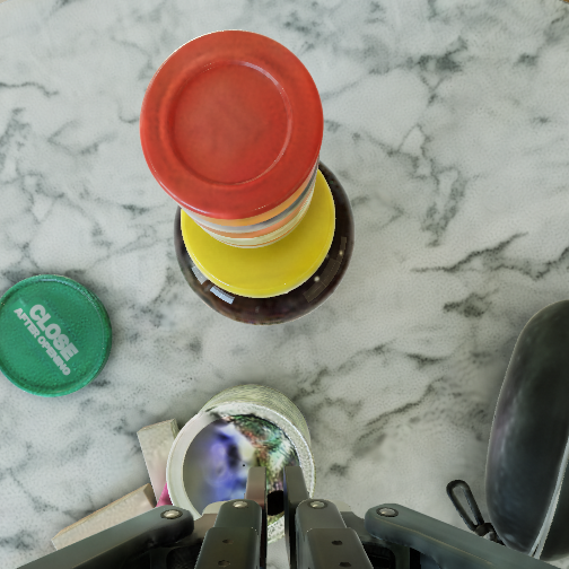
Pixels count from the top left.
closer to fingertips, the black oval case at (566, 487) vs the green lid at (34, 335): The black oval case
